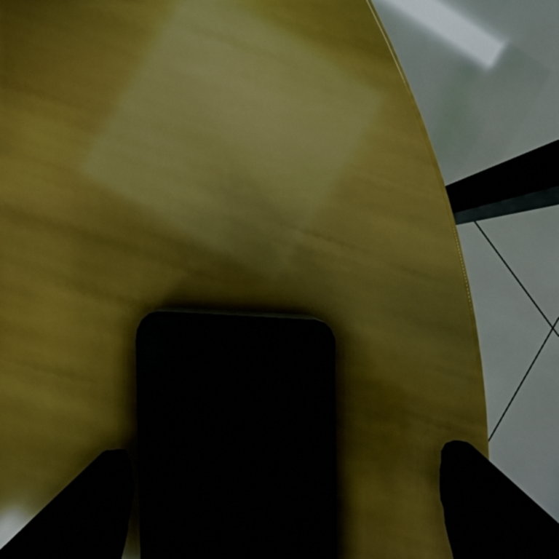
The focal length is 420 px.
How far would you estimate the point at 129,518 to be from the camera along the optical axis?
4.47 inches

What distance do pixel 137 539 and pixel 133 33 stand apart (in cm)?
13.6

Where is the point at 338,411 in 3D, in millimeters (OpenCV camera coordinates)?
(17, 37, 117)

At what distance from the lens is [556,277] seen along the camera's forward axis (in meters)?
0.843

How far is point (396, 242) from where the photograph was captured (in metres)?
0.116

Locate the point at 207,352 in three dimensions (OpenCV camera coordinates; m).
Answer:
(-0.017, 0.017, 0.098)

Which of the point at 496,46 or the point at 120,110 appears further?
the point at 496,46

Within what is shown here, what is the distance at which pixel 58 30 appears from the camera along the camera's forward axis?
4.28 inches

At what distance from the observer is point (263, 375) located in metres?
0.098

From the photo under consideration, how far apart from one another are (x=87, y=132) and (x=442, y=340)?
0.112m

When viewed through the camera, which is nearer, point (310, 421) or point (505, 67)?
point (310, 421)

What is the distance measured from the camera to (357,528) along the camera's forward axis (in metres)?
0.118

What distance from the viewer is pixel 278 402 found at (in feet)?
0.324

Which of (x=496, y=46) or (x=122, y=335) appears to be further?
(x=496, y=46)

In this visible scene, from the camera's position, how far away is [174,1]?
11.0 centimetres

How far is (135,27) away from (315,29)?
0.156ft

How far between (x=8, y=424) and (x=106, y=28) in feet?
0.352
